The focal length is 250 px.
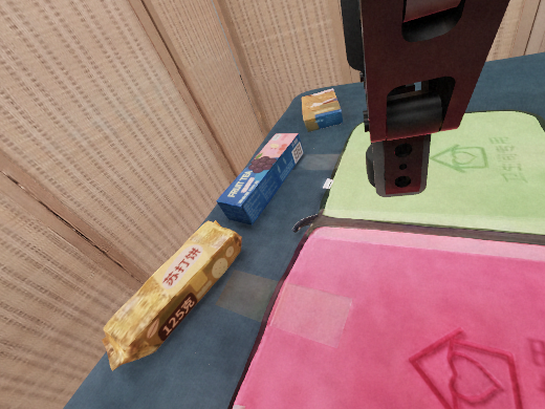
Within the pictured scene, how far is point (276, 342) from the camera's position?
26.1 cm

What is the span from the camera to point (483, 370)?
7.65 inches

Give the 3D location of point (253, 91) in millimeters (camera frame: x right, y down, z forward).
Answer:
(-90, -555, 1252)

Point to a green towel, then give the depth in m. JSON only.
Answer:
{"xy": [524, 176], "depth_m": 0.308}

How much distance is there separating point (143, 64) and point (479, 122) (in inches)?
31.15

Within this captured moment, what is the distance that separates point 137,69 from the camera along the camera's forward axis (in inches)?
27.27

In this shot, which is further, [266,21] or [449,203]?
[266,21]

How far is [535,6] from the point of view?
651 millimetres

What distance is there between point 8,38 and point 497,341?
904 mm

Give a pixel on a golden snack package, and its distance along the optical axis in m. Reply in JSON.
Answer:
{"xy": [122, 332], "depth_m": 0.281}

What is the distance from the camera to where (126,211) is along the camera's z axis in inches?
30.60

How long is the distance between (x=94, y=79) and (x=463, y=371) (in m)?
0.857

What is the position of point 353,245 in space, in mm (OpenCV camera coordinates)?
(104, 52, 315)

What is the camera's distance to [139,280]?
86.0 cm

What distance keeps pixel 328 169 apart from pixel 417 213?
0.177 m

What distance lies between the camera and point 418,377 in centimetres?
20.5

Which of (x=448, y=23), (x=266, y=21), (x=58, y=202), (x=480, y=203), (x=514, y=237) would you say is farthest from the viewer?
(x=266, y=21)

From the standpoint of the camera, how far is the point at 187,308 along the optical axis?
0.315 metres

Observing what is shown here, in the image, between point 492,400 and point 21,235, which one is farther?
point 21,235
